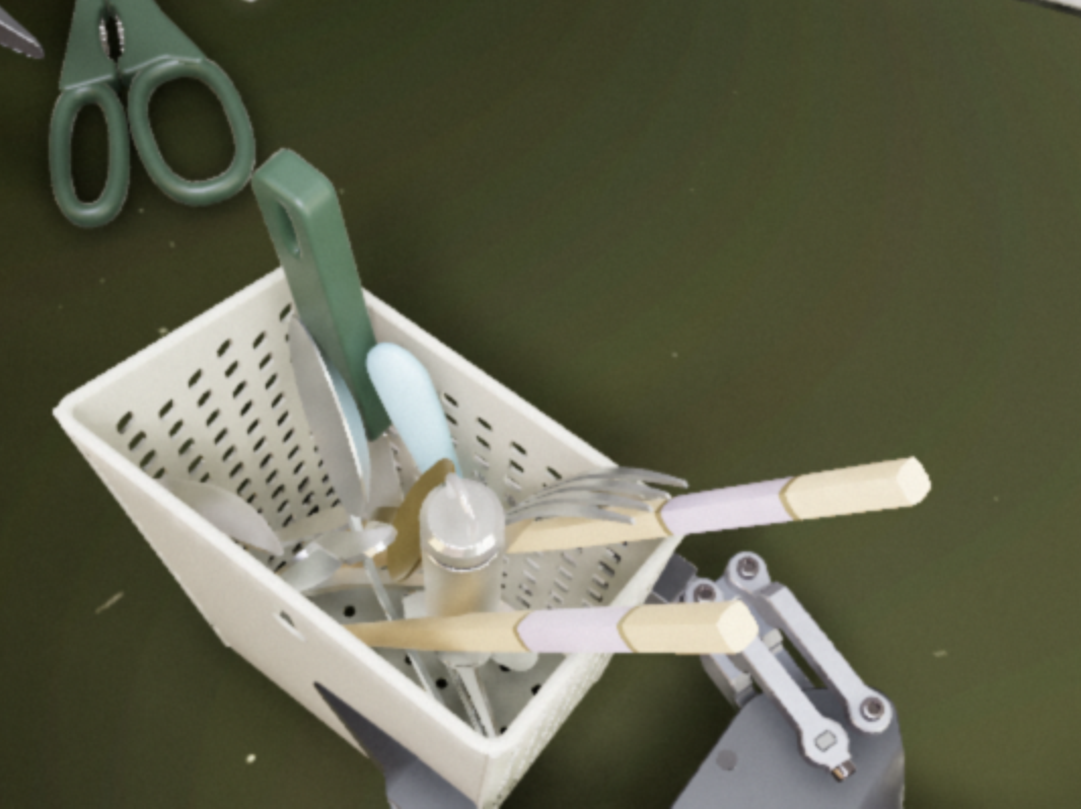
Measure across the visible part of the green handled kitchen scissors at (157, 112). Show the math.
True size ~ 6.9 cm
Opposite edges: (53, 112), (247, 112)
Size in pixels = 247 - 53 = 194 px
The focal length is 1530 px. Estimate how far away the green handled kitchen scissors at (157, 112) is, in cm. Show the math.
Distance from the camera = focal length * true size / size in pixels = 1530 * 6.9 / 194 = 54.4 cm
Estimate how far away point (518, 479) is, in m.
0.38
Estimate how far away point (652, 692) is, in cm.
45.9
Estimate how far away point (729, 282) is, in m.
0.52
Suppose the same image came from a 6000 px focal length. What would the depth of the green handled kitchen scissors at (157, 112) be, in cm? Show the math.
Distance from the camera = focal length * true size / size in pixels = 6000 * 6.9 / 194 = 213.4 cm
